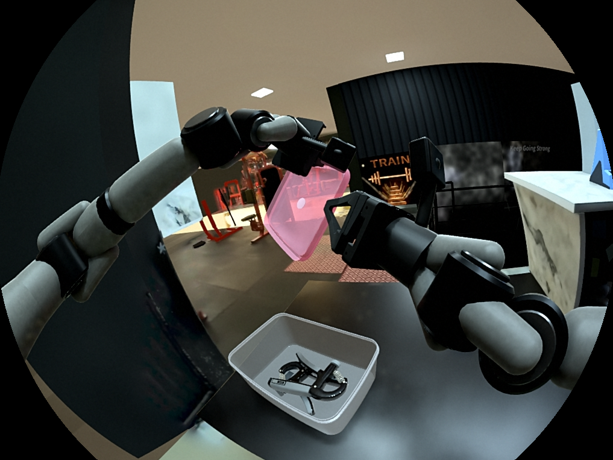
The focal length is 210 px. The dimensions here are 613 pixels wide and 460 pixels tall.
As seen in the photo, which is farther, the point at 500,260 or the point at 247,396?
the point at 247,396

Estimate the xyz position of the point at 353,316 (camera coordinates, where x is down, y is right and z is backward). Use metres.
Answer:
(0.245, 0.133, -0.560)

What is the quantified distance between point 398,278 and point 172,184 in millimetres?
261

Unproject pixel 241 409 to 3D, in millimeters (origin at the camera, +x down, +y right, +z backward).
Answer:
(383, -139, -330)

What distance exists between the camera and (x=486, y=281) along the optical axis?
0.279 ft

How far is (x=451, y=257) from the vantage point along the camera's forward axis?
0.11 meters

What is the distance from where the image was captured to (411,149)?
0.18 m

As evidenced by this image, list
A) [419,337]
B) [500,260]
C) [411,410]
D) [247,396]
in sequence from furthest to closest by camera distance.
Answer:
[419,337], [247,396], [411,410], [500,260]

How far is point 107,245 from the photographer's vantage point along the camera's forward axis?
0.19m

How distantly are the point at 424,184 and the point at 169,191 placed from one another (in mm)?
282

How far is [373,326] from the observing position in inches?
19.79

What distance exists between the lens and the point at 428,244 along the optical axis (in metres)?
0.15

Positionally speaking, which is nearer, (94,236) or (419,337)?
(94,236)

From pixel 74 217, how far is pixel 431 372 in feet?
2.15

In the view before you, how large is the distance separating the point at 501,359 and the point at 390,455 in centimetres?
31.9

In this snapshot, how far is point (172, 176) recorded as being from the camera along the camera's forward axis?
0.677ft

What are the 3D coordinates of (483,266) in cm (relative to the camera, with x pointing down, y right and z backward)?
(2.1, 10.2, -9.3)

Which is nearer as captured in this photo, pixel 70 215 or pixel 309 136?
pixel 70 215

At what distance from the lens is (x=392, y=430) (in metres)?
0.23

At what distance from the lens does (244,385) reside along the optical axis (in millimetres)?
395

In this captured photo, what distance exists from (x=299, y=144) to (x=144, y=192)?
23.2 centimetres

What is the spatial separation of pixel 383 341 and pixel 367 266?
359mm

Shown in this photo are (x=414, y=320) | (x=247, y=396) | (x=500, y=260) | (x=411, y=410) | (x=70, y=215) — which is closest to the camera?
(x=500, y=260)
